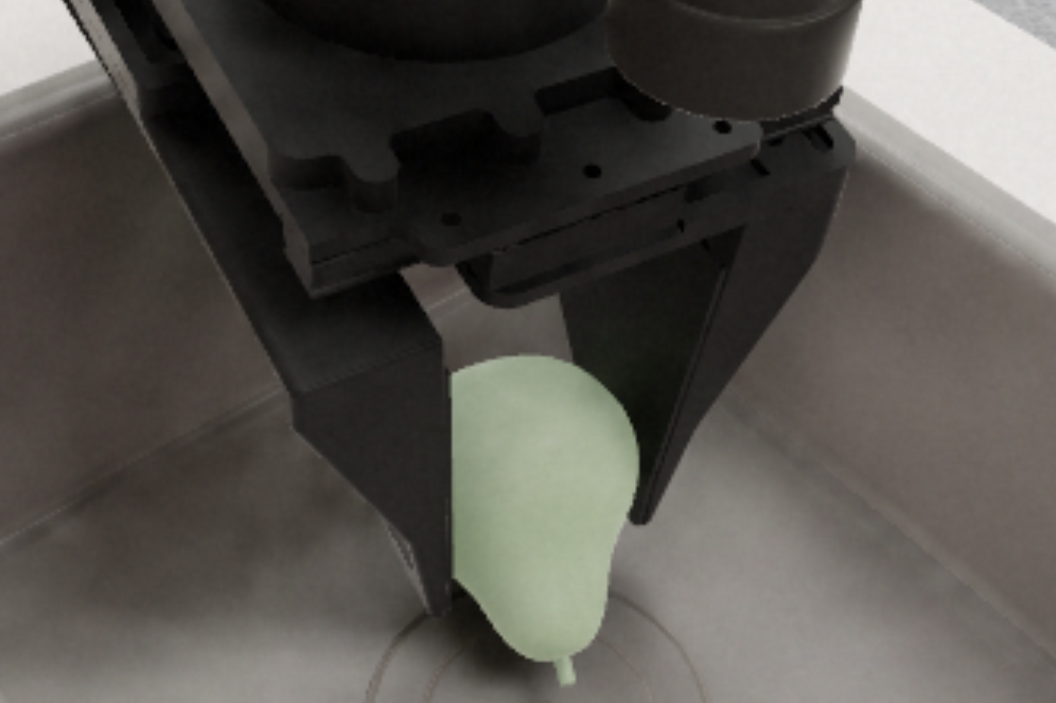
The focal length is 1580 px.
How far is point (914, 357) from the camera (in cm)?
27.7
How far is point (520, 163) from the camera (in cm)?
19.8
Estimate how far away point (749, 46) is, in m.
0.154
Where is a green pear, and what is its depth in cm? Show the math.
Location: (535, 507)
Edges: (545, 356), (545, 660)
Size in pixels = 660 - 356 = 304 px
Physical size ≈ 4.9 cm
Distance = focal length * physical size / size in pixels = 1580 * 4.9 / 304 = 25.5 cm
